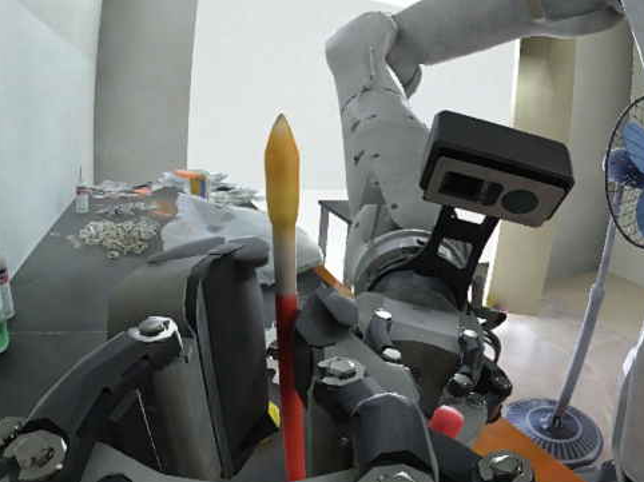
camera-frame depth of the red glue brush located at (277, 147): 0.11 meters
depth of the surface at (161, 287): 0.08 meters
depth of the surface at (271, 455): 0.35 meters
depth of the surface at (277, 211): 0.11 meters
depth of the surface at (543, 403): 1.50 meters
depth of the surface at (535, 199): 0.18 meters
